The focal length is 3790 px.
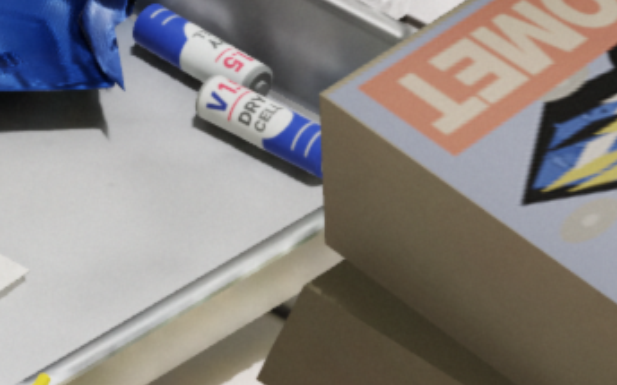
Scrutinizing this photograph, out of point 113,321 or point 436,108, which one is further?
point 113,321

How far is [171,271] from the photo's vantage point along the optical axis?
3.548 ft

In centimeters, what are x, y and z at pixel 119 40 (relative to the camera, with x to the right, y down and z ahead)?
(-5.9, -4.7, 118.0)

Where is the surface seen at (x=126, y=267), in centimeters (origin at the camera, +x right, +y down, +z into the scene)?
(-5.2, 2.1, 108.1)

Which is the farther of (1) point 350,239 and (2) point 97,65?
(2) point 97,65

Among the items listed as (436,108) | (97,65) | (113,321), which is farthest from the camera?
(97,65)

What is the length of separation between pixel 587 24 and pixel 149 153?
308 millimetres

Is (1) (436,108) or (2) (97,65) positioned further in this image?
(2) (97,65)

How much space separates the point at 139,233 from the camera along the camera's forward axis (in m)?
1.09

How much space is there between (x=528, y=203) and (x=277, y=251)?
0.24 m

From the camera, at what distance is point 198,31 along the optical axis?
1.16m

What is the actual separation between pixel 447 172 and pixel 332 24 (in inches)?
13.57

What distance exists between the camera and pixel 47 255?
108.3 cm

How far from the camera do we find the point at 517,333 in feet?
2.62

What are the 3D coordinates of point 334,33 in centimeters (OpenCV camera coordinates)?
(0.8, -4.8, 114.0)

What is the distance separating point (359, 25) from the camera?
44.59 inches

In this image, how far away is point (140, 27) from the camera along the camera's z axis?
116.7 cm

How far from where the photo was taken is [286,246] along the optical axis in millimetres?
1032

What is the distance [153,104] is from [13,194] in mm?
65

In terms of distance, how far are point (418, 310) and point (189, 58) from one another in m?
0.34

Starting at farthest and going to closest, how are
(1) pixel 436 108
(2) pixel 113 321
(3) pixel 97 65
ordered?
1. (3) pixel 97 65
2. (2) pixel 113 321
3. (1) pixel 436 108

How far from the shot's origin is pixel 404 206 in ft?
2.66

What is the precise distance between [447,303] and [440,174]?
3.2cm
